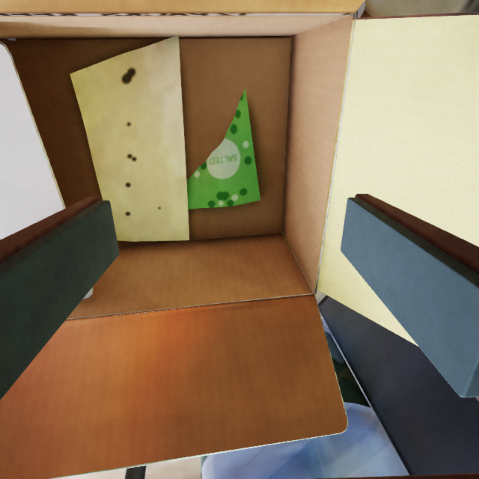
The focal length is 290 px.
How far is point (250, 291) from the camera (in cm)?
26.7
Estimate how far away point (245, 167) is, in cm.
29.8
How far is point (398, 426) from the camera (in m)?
0.328
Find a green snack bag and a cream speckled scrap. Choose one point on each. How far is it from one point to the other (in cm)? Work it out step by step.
Green snack bag: at (222, 188), depth ≈ 30.6 cm
Cream speckled scrap: at (156, 202), depth ≈ 30.5 cm
Difference in the image plane ≈ 7.1 cm
Depth difference = 30.6 − 30.5 = 0.1 cm
Distance = √(difference in the image plane² + depth difference²) = √(7.1² + 0.1²) = 7.1 cm
